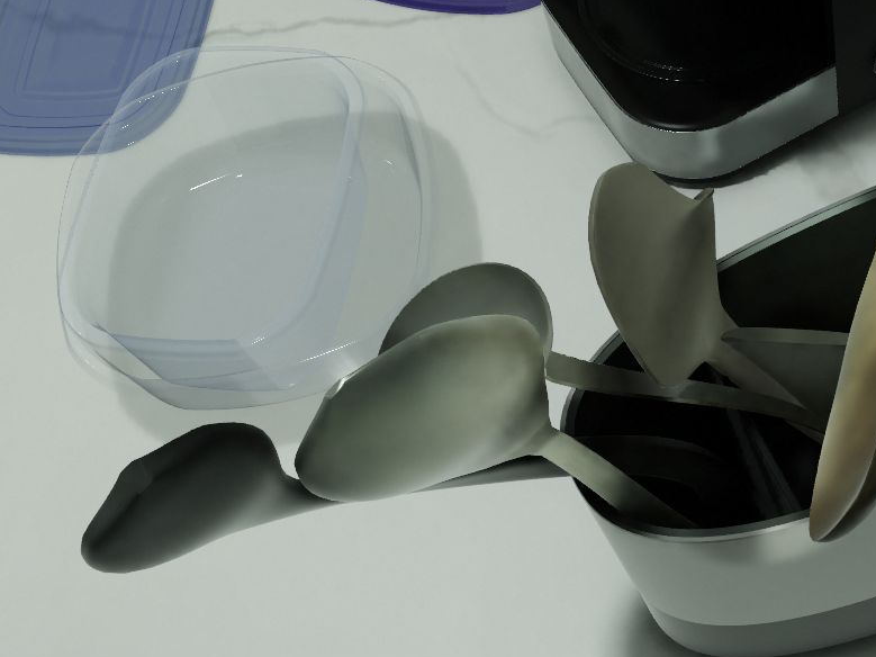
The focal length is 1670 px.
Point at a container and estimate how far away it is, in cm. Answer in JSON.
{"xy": [166, 282], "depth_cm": 75.3}
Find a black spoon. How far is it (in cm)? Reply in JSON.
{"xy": [193, 475], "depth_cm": 34.7}
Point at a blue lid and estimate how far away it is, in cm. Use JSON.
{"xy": [89, 20], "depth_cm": 84.9}
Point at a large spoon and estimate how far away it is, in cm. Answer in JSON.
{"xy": [431, 430], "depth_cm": 39.9}
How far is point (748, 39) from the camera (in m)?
0.728
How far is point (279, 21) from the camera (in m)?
0.834
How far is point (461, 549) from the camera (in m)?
0.681
